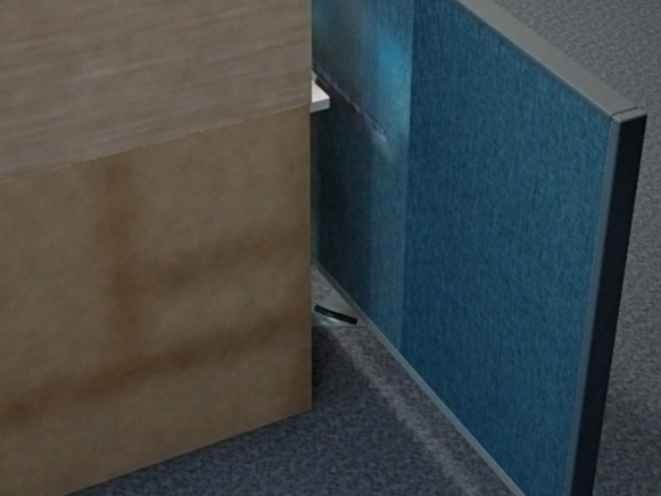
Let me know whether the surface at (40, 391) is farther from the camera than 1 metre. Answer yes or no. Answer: Yes.
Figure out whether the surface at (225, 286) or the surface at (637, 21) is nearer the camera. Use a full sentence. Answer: Measured from the camera, the closer of the surface at (637, 21) and the surface at (225, 286) is the surface at (225, 286).
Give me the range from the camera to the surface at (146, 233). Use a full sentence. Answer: Measured from the camera, the surface at (146, 233) is 2.3 metres away.
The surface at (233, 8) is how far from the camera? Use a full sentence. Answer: The photo places the surface at (233, 8) at a depth of 2.1 metres.
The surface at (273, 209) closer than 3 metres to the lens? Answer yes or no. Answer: Yes.
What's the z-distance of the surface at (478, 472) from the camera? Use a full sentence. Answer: The photo places the surface at (478, 472) at a depth of 2.5 metres.
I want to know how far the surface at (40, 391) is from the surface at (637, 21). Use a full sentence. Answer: Measured in 3D, the distance from the surface at (40, 391) to the surface at (637, 21) is 2.2 metres.
